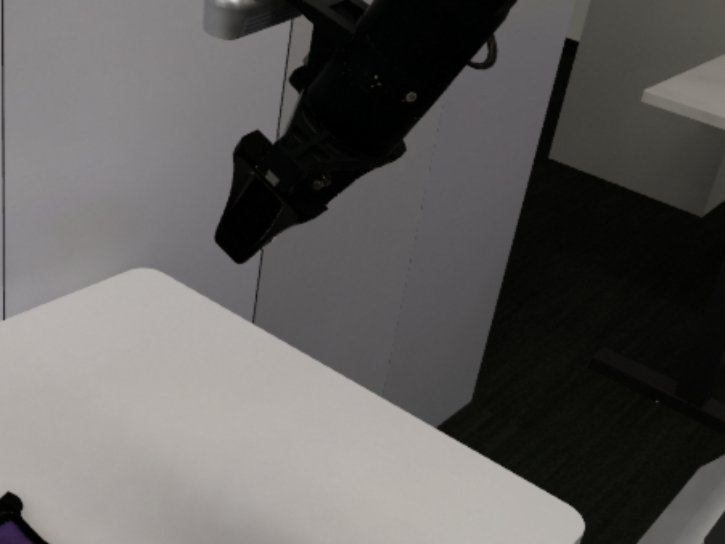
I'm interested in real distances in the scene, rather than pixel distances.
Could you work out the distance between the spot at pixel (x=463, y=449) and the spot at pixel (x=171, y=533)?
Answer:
308 mm
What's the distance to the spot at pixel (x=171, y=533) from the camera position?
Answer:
847 mm
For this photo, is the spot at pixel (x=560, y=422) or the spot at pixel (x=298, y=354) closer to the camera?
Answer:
The spot at pixel (x=298, y=354)
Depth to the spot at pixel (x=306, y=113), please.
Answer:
538 mm
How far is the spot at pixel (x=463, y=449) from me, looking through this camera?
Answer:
1012 mm
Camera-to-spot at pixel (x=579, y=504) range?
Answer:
2151 mm
